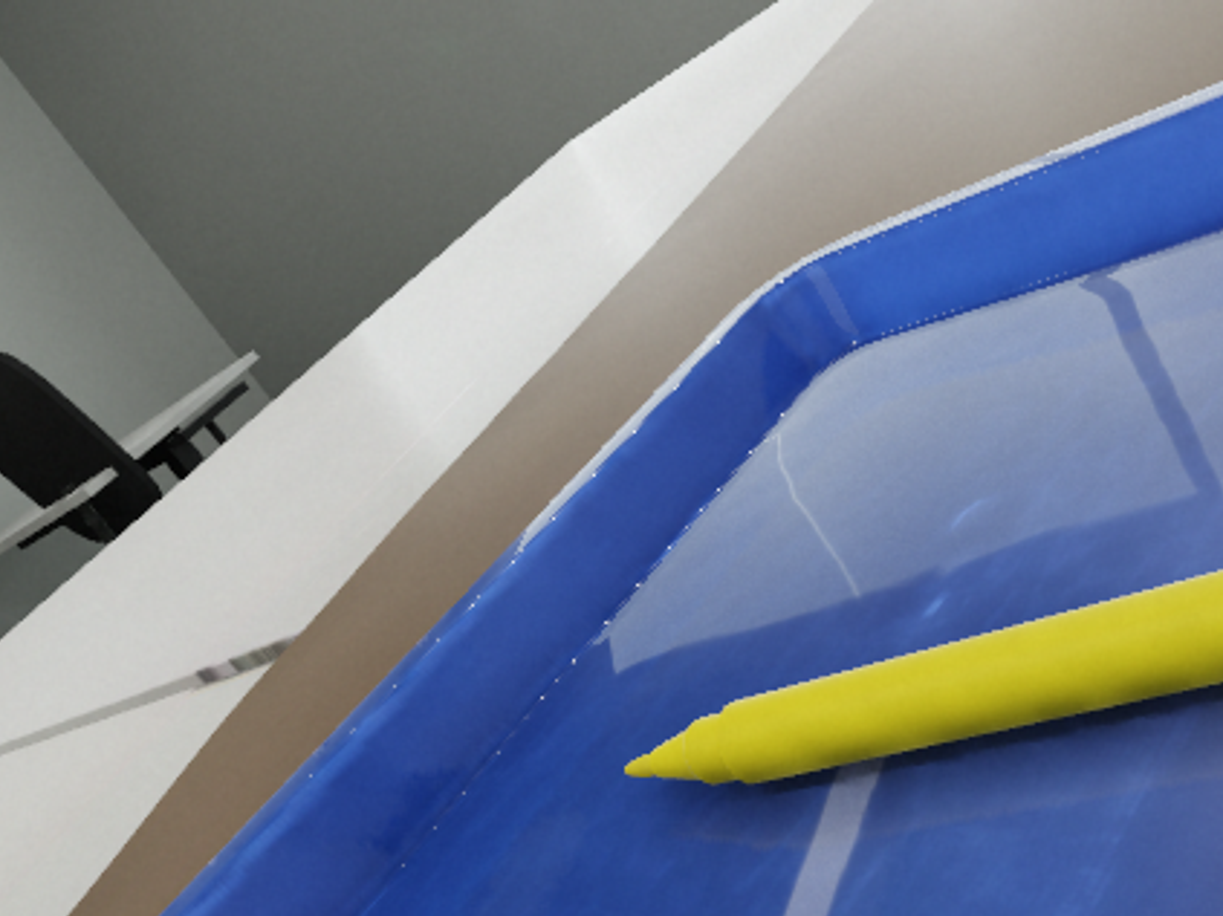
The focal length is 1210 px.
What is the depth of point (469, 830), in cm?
28.3
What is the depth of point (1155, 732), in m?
0.18
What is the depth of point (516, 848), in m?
0.26
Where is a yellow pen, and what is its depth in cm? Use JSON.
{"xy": [1082, 671], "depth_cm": 18.0}
